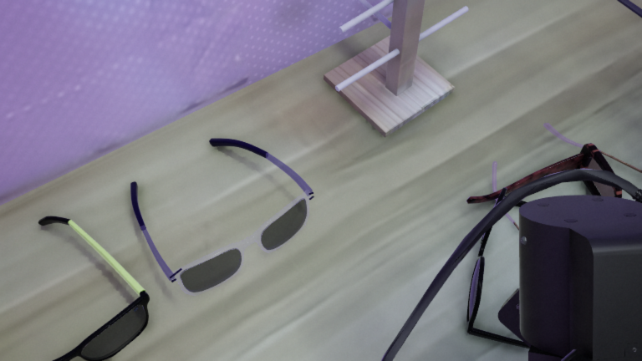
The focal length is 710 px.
which is deeper the clear frame sunglasses @ (x=191, y=281) or the surface at (x=607, y=22)
The surface at (x=607, y=22).

If I'm looking through this camera, how far away is the black sunglasses @ (x=139, y=317)? Use cm. Round it. Spell it out.
Fifty-six centimetres.

Range to the wooden display rack @ (x=389, y=91)? Use cm. Round it. Spell it out.
Seventy-two centimetres.

Does the surface at (x=496, y=46) appear closer to the camera than the surface at (x=33, y=307) in this picture?
Nope.

Compute the depth of the surface at (x=273, y=338) in camera coordinates. Use cm. Round it. Spell it out.
Fifty-eight centimetres.

